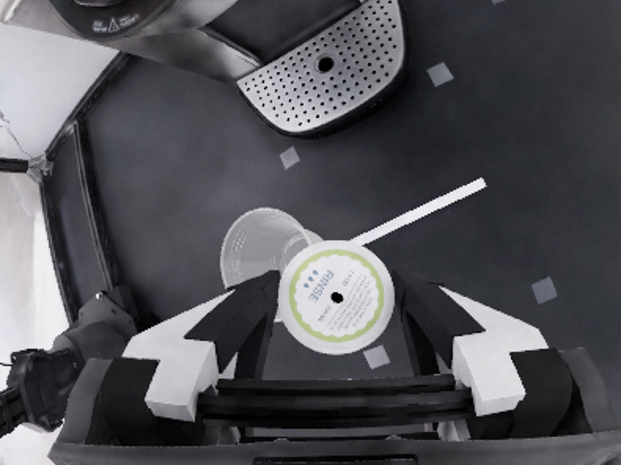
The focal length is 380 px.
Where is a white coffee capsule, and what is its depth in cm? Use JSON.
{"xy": [338, 314], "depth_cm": 16.0}
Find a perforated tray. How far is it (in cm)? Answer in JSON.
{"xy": [291, 126], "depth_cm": 33.1}
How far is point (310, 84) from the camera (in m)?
0.32
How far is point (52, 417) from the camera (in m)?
0.33
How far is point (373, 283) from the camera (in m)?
0.16
